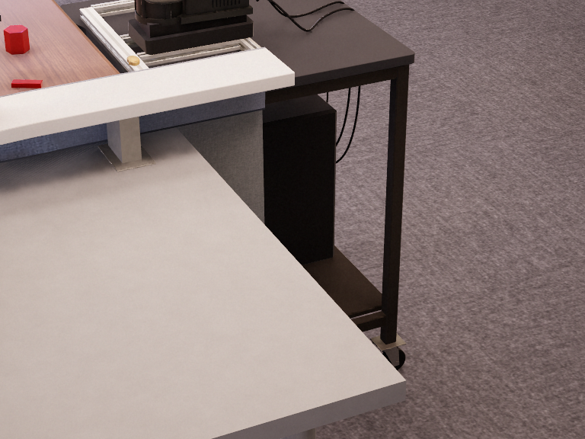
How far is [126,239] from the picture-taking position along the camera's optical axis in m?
1.717

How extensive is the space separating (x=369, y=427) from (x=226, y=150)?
0.699 metres

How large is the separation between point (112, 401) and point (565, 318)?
1597 millimetres

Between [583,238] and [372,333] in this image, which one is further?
[583,238]

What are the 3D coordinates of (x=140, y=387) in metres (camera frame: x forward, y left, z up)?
(1.441, 0.168, -0.185)

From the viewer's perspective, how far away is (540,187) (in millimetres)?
3320

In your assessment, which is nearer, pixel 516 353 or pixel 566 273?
pixel 516 353

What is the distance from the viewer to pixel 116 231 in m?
1.736

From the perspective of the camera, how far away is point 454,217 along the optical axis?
3188 mm

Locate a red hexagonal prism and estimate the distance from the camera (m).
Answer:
(20,46), 2.245 m

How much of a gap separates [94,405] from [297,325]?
26.8cm

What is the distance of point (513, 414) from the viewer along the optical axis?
99.46 inches

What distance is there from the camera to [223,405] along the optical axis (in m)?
1.414

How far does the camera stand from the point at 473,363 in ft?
8.754

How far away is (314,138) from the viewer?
8.398 feet

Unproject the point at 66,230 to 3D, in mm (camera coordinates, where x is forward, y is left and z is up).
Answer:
(1738, 300, -15)

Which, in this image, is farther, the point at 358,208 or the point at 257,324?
the point at 358,208

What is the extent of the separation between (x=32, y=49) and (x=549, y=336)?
123.0 centimetres
